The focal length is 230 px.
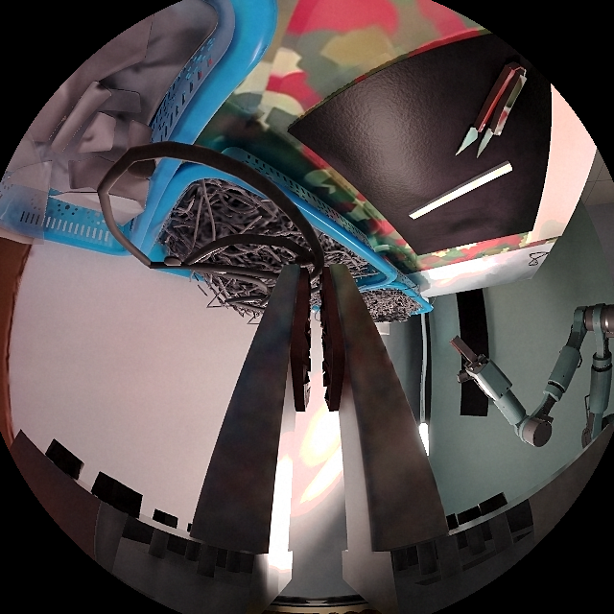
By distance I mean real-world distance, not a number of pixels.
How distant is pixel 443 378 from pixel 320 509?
71.7 centimetres

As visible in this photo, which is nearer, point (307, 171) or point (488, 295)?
point (307, 171)

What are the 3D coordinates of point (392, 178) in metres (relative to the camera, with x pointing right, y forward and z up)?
(0.082, 0.183, 0.122)

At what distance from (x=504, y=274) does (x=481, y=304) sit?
0.313 metres

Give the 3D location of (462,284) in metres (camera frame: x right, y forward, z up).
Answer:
(0.401, 0.491, 0.058)

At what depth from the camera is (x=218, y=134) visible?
134mm

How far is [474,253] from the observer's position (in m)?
0.324

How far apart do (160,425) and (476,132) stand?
45.4cm

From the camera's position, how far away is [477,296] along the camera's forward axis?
679mm

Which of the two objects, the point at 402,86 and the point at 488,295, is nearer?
the point at 402,86

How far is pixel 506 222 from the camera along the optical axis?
211 millimetres

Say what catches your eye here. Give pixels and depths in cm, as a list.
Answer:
- white strip (425, 207): 21.4 cm
- black board (411, 145): 13.9 cm
- white sheet (456, 275): 43.5 cm

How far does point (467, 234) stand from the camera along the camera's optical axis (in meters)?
0.262

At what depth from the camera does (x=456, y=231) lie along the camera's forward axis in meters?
0.260

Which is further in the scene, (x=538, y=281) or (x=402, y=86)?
(x=538, y=281)

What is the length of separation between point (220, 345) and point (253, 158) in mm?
257

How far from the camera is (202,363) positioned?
0.295 m

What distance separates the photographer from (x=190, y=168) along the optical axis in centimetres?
10.1
